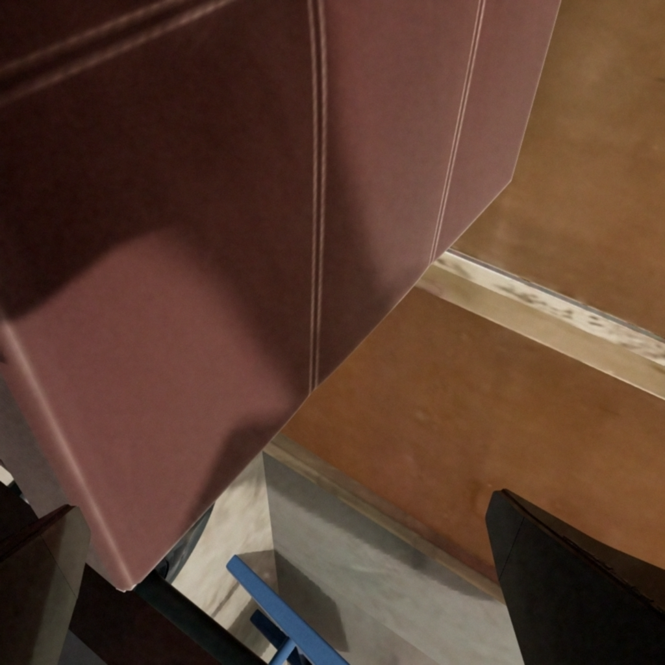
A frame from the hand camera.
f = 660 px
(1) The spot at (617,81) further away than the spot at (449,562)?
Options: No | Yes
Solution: No
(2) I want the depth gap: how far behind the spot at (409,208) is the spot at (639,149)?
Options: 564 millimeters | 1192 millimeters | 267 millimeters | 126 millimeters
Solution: 126 millimeters
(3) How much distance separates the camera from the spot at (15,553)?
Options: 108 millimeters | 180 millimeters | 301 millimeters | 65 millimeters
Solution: 108 millimeters
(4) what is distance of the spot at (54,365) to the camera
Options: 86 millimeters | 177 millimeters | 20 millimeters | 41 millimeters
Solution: 177 millimeters
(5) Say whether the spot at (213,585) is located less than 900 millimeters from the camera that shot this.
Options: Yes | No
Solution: No
